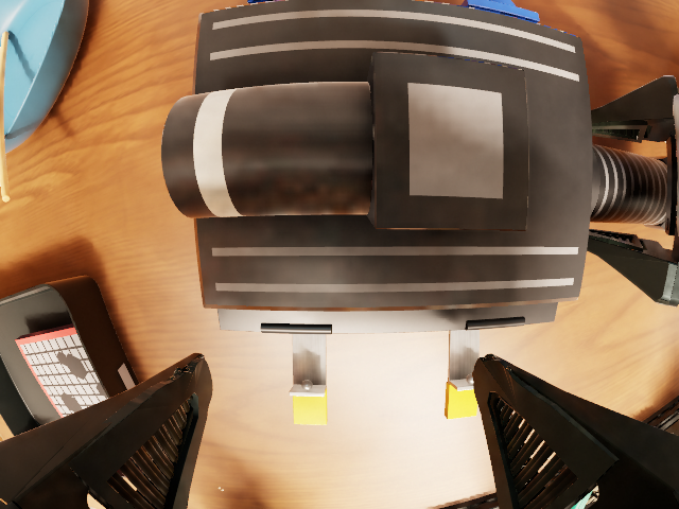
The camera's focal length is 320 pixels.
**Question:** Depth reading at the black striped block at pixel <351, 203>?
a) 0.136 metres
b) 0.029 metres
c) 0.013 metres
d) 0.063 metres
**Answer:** d) 0.063 metres

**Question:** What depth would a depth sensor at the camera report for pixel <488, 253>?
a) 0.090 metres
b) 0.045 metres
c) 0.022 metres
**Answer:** a) 0.090 metres

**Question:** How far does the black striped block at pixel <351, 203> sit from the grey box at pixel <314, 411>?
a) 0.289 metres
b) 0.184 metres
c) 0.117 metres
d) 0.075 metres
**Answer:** c) 0.117 metres

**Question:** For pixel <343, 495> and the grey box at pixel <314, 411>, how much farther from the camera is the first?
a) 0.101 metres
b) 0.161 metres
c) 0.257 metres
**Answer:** a) 0.101 metres

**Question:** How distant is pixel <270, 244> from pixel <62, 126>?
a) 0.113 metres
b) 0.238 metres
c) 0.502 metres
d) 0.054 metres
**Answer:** b) 0.238 metres

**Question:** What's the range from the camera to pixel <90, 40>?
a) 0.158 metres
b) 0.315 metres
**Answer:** a) 0.158 metres

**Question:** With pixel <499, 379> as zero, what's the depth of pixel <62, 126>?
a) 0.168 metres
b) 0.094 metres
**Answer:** b) 0.094 metres

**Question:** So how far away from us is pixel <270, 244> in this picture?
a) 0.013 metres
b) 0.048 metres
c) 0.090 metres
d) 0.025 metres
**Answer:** c) 0.090 metres

